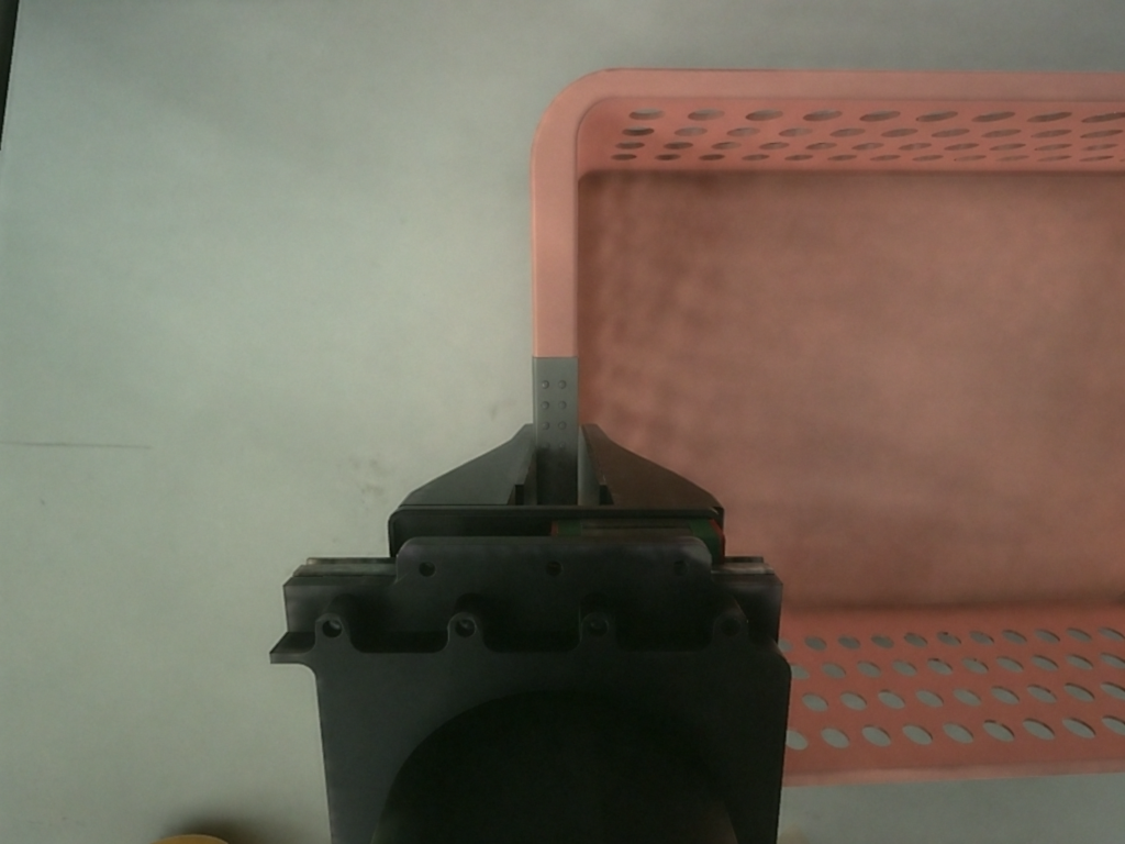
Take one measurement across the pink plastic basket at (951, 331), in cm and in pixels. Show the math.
Physical span ~ 21.3 cm
Edges: (827, 69), (827, 785)
Apparent span = 785 - 69 = 716 px
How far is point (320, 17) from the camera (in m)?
0.200
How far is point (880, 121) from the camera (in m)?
0.148
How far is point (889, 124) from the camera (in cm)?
15.1
